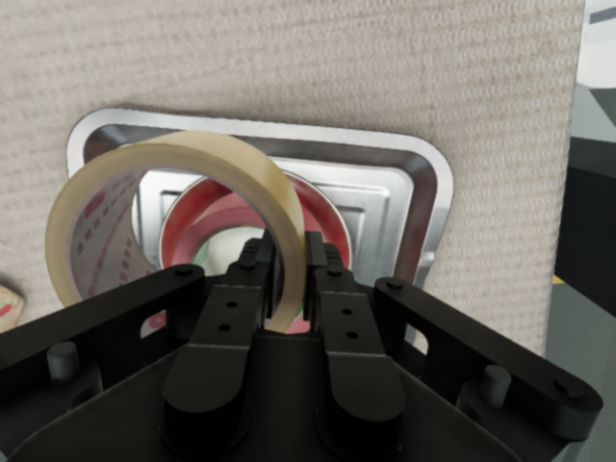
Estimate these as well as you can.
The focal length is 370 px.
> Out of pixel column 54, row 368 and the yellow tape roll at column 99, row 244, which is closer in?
Pixel column 54, row 368
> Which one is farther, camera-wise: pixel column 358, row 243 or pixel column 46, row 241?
Pixel column 358, row 243
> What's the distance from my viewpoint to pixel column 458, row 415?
0.067 metres
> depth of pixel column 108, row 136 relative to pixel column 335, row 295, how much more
0.147 metres
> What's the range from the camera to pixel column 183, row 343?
0.108 metres
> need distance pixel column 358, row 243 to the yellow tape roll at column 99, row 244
0.175 metres
